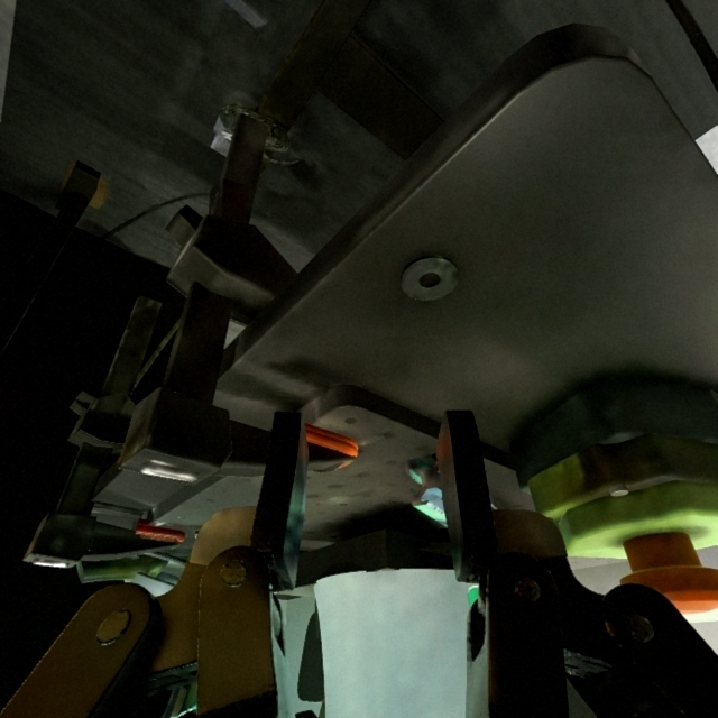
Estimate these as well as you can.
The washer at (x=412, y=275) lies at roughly 0.146 meters from the camera.
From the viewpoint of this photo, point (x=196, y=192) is 1.067 meters away.
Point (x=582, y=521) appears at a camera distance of 0.198 meters.
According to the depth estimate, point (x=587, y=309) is 0.164 meters from the camera.
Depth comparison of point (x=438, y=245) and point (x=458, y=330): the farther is point (x=458, y=330).
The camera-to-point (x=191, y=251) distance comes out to 0.208 meters.
